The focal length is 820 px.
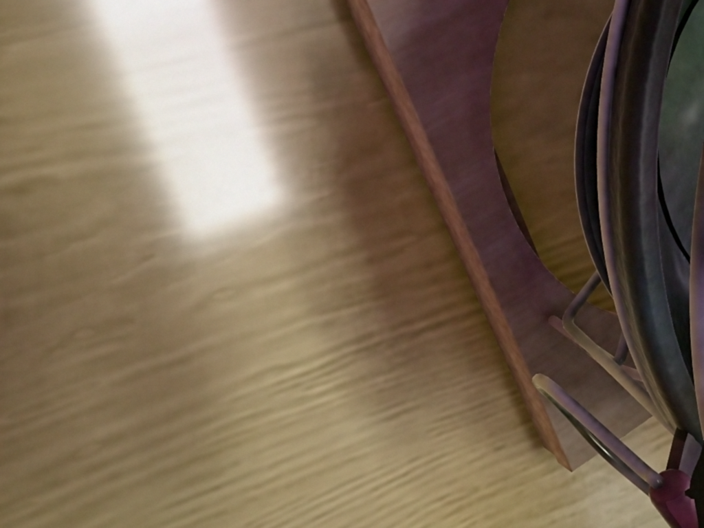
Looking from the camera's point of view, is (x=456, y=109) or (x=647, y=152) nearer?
(x=647, y=152)

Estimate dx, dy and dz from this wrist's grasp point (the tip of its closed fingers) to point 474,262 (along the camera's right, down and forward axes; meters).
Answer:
(0.048, -0.020, 0.205)

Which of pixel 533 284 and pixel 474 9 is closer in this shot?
pixel 474 9

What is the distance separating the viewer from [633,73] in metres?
0.162

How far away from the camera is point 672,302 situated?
0.777 ft

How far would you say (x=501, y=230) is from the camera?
29.9 centimetres

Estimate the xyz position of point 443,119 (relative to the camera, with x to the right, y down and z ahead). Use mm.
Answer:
(31, -50, 284)

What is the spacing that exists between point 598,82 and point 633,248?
105mm

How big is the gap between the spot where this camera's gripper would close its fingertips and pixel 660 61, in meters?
0.106

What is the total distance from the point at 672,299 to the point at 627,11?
9.9cm

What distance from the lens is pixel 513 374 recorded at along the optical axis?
0.338 m

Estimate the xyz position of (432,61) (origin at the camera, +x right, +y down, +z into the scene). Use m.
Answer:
(0.027, -0.069, 0.278)

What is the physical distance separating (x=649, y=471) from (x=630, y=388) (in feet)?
0.155

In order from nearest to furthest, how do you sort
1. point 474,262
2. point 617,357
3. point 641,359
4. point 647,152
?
point 647,152 → point 641,359 → point 617,357 → point 474,262

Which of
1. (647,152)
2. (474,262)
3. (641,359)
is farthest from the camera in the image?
(474,262)

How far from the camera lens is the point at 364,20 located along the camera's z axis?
27.8 cm

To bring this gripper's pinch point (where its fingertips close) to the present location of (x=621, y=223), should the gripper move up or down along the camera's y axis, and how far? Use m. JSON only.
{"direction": "up", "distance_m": 0.028}

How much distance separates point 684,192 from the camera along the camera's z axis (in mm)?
246

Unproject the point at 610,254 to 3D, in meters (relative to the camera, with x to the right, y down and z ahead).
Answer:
(0.057, -0.002, 0.180)

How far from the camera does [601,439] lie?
18.6cm

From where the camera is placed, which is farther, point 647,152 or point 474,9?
point 474,9

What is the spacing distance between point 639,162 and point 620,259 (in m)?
0.023

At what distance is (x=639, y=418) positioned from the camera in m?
0.336

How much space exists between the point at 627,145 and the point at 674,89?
87 millimetres

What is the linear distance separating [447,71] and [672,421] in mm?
143

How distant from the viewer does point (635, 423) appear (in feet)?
1.102
